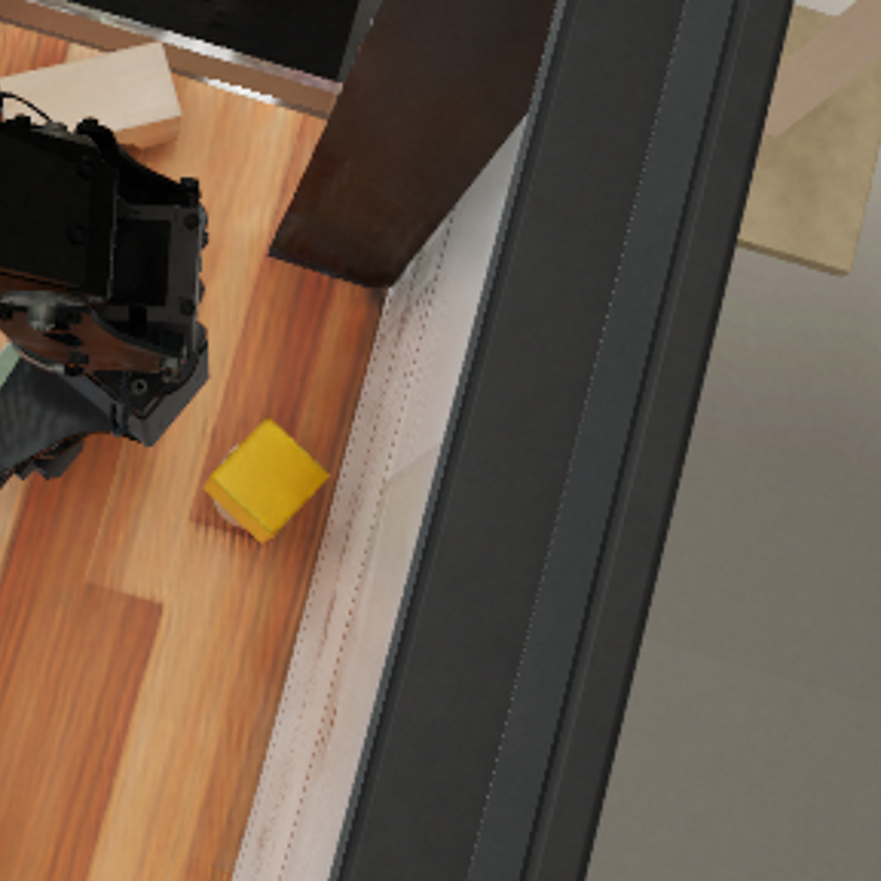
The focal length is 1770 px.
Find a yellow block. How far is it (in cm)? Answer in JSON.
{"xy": [249, 478], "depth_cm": 59.0}
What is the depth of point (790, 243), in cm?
123.0
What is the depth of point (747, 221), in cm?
123.0
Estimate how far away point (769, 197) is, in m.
1.234
